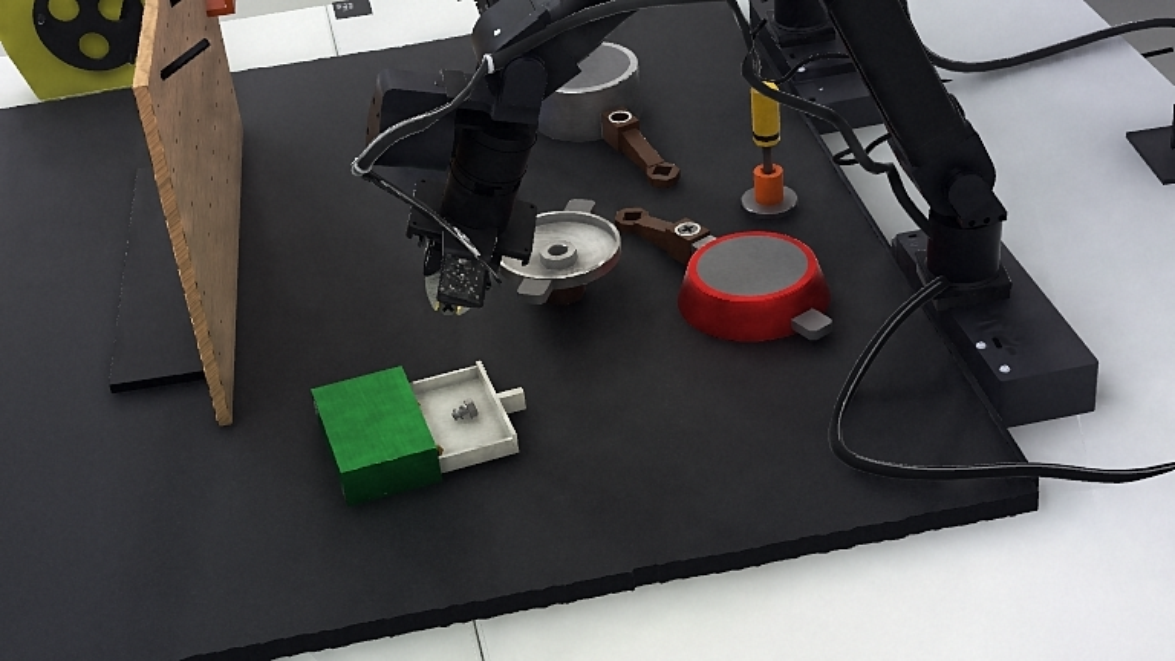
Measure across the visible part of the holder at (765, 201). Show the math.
Actual size ≈ 4.9 cm
Edge pixels: (745, 192), (795, 192)
Apparent size = 795 − 745 = 50 px
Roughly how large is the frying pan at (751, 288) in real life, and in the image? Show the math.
Actual size ≈ 13.2 cm
Edge pixels: (681, 286), (827, 286)
Apparent size = 827 − 681 = 146 px
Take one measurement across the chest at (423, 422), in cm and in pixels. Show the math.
Actual size ≈ 17.4 cm
Edge pixels: (327, 448), (524, 396)
Apparent size = √((524 − 327)² + (448 − 396)²) = 204 px
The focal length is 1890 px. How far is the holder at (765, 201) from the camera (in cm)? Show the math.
Distance from the camera = focal length × actual size / apparent size = 1890 × 4.9 / 50 = 185.2 cm
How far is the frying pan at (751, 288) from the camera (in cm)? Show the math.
Distance from the camera = focal length × actual size / apparent size = 1890 × 13.2 / 146 = 170.9 cm
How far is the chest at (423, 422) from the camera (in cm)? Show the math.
Distance from the camera = focal length × actual size / apparent size = 1890 × 17.4 / 204 = 161.2 cm
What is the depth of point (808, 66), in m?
2.03
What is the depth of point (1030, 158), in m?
1.93
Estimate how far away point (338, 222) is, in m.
1.91
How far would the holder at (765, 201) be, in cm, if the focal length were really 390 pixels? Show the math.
Distance from the camera = focal length × actual size / apparent size = 390 × 4.9 / 50 = 38.2 cm
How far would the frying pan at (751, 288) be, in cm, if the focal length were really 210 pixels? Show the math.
Distance from the camera = focal length × actual size / apparent size = 210 × 13.2 / 146 = 19.0 cm
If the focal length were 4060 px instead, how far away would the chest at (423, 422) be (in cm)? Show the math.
Distance from the camera = focal length × actual size / apparent size = 4060 × 17.4 / 204 = 346.3 cm
